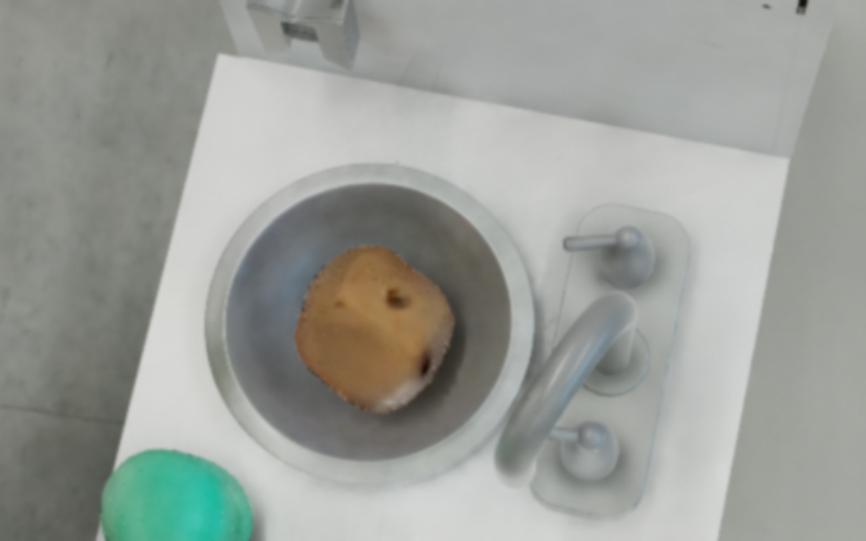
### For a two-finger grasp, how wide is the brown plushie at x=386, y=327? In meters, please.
Approximately 0.08 metres

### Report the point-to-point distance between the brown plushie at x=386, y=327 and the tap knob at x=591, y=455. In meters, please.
Approximately 0.13 metres

